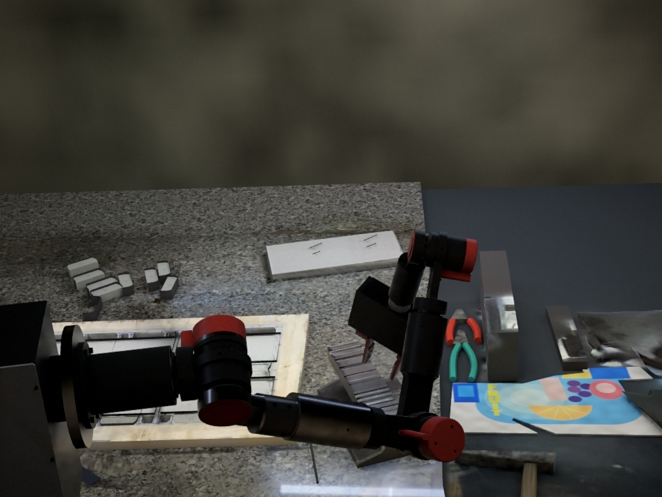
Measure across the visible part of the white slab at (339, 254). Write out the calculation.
Real size ≈ 29.6 cm
Edge pixels: (269, 263), (400, 247)
Apparent size = sqrt((400 - 269)^2 + (263 - 247)^2) = 132 px
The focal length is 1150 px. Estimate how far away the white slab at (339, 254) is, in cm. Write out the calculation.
Depth = focal length * real size / apparent size = 1150 * 29.6 / 132 = 257.9 cm
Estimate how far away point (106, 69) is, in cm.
351.9
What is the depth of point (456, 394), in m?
2.137
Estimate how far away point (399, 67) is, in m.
3.459
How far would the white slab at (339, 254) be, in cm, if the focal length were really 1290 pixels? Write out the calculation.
Depth = focal length * real size / apparent size = 1290 * 29.6 / 132 = 289.3 cm
